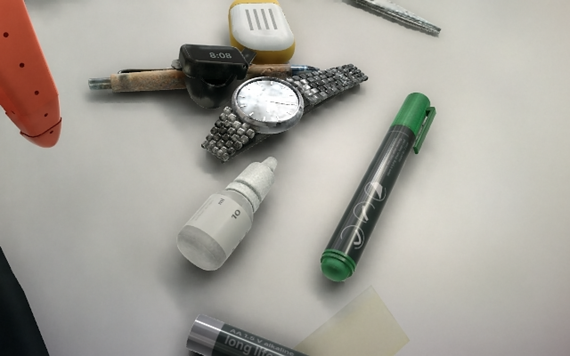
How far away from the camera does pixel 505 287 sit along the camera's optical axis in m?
0.20

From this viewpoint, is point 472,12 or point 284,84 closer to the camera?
point 284,84

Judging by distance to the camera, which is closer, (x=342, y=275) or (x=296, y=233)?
(x=342, y=275)

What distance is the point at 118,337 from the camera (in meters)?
0.18

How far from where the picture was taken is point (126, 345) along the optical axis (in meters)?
0.17

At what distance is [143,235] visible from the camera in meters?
0.20

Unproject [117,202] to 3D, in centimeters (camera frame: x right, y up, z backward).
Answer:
(-8.1, -1.2, -21.4)

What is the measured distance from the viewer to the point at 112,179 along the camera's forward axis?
0.726 ft

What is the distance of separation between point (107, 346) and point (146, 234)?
0.05 m

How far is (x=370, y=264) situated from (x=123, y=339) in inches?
4.37

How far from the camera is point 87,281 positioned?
0.619ft

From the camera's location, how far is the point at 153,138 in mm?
240

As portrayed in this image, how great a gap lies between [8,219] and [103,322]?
0.07 metres

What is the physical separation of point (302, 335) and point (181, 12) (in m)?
0.24

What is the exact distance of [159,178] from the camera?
0.736 feet

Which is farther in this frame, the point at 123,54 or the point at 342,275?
the point at 123,54

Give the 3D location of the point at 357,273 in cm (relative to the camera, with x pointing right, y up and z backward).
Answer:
(3.3, -4.4, -20.3)
